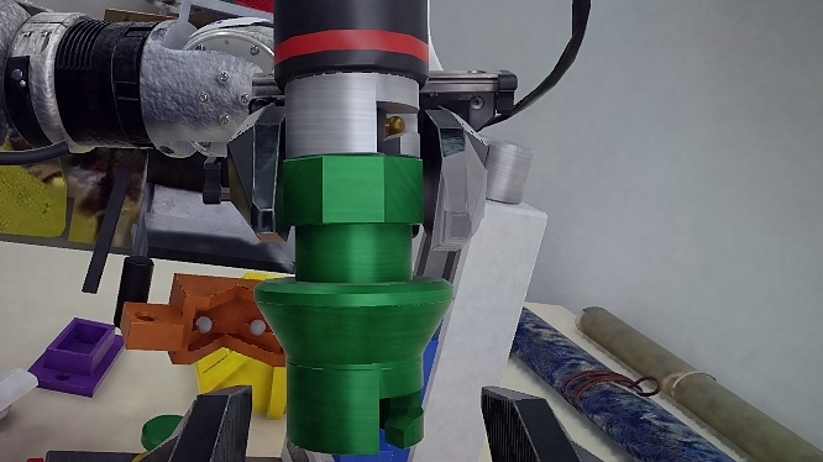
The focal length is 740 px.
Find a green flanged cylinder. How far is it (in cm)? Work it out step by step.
Position in the image: (352, 282)
Edges: (321, 155), (389, 443)
Apparent span = √((389 − 321)² + (443 − 155)²) = 296 px
Physical span ≈ 6.2 cm
Distance = focal length × physical span ÷ apparent span = 740 × 6.2 ÷ 296 = 15.5 cm
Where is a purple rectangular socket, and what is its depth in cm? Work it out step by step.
Position in the image: (80, 366)
Edges: (52, 341), (105, 376)
Apparent span = √((105 − 52)² + (376 − 341)²) = 64 px
Physical span ≈ 4.9 cm
Distance = focal length × physical span ÷ apparent span = 740 × 4.9 ÷ 64 = 56.7 cm
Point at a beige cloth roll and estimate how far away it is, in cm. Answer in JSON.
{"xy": [755, 430], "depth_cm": 69.3}
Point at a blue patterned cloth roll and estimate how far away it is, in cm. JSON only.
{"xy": [612, 411], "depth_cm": 65.8}
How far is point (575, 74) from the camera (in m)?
1.169
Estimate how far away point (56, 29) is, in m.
0.322
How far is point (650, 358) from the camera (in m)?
0.836
